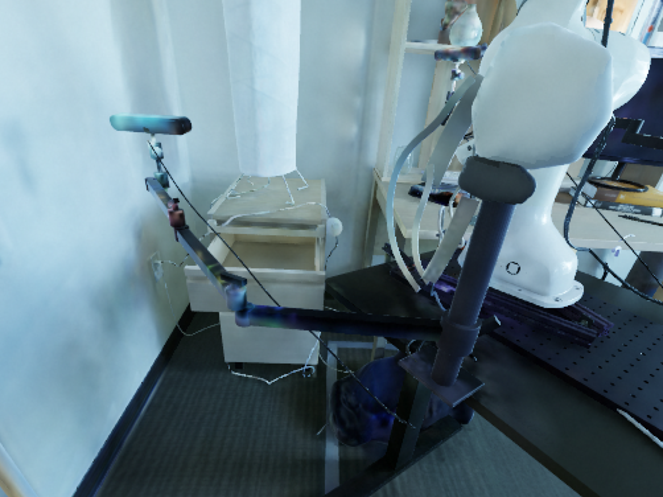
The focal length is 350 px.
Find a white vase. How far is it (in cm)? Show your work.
Pixel: (466, 24)
Opposite edges: (442, 22), (480, 22)
Span in pixels = 480 - 442 = 38 px
True span ≈ 13.1 cm
Depth = focal length × true span / span in pixels = 350 × 13.1 / 38 = 120.7 cm
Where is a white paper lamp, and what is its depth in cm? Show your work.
Pixel: (266, 153)
Opposite edges: (231, 92), (298, 90)
Span in pixels = √((298 - 231)² + (92 - 90)²) = 67 px
True span ≈ 22.3 cm
Depth = focal length × true span / span in pixels = 350 × 22.3 / 67 = 116.5 cm
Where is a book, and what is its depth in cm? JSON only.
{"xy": [649, 200], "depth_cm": 126.5}
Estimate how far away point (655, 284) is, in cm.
172.3
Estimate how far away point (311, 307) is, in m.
1.03
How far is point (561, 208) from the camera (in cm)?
129.6
